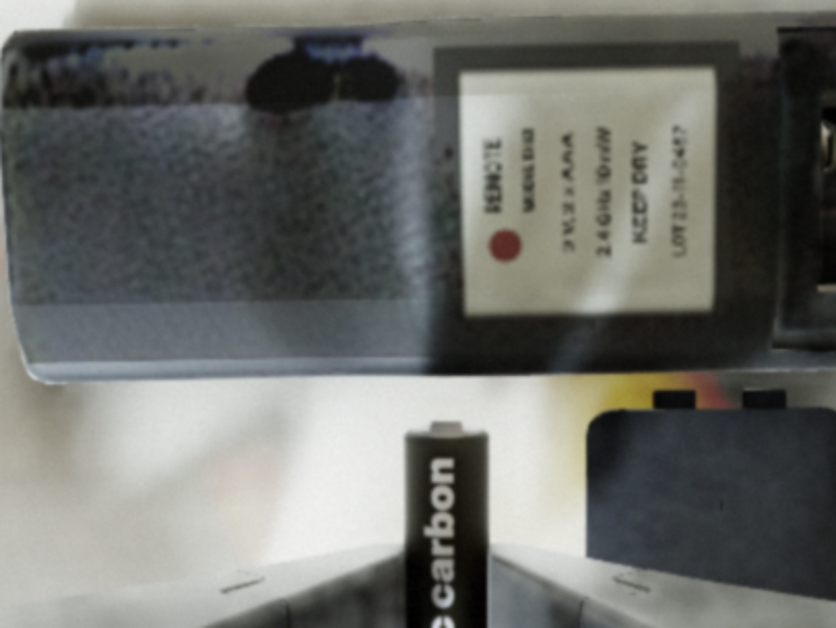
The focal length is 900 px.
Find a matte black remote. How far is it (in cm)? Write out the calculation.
Pixel: (744, 201)
Opposite edges: (492, 16), (500, 375)
Size in pixels = sqrt((500 - 492)**2 + (375 - 16)**2) = 359 px
True size ~ 4.0 cm
Distance from the camera = focal length * true size / size in pixels = 900 * 4.0 / 359 = 10.0 cm
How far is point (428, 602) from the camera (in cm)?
10.4
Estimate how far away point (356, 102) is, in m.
0.099
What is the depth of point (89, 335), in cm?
10.4
